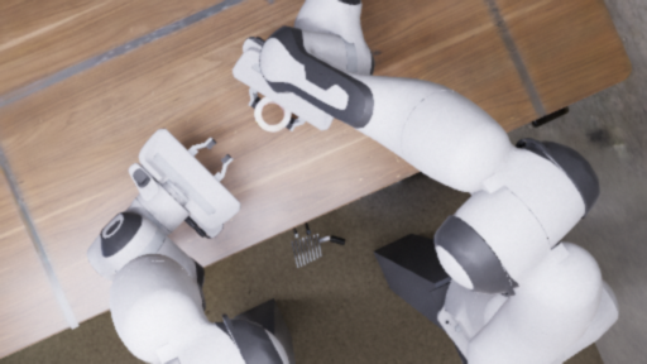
Operator: Compute the depth of the surface at (94,290) in camera coordinates.
Robot: About 4.5 feet.
Operator: Depth comparison between the white roll near (287,114) and the surface at (259,306): which is farther?
Robot: The surface at (259,306).
Operator: Let me know the depth of the surface at (565,20).
Robot: About 4.8 feet.
Operator: At what distance from the camera does the surface at (276,128) appear?
Robot: About 4.2 feet.
